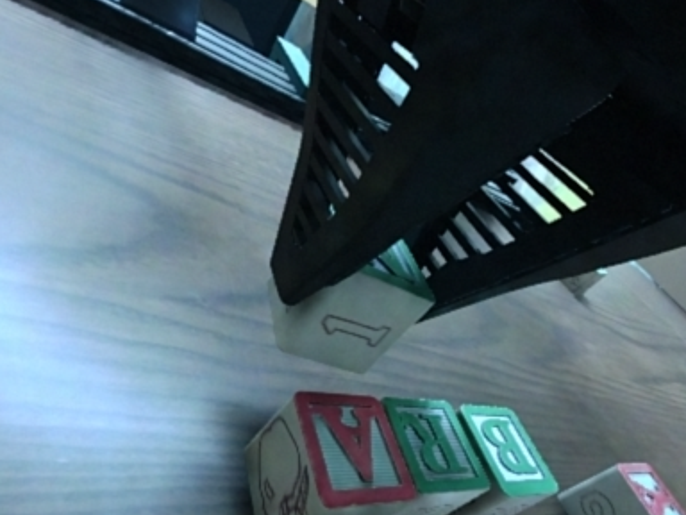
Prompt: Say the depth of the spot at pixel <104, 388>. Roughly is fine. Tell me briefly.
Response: Looks like 11 centimeters.

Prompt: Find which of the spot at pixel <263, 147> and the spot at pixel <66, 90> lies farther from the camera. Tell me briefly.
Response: The spot at pixel <263, 147> is farther.

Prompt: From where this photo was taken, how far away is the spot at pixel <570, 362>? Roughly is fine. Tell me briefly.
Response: 32 centimeters.

